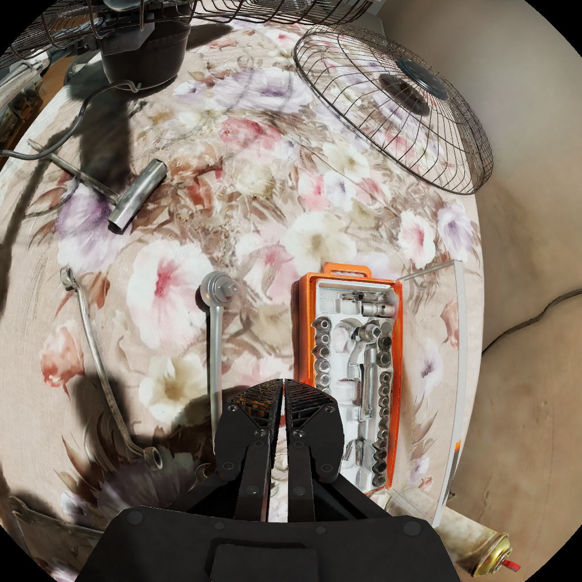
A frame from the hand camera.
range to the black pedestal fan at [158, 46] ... 172 millimeters
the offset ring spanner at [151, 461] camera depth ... 169 millimeters
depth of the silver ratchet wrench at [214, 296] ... 205 millimeters
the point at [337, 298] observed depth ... 251 millimeters
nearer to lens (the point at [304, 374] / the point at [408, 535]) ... the point at [408, 535]
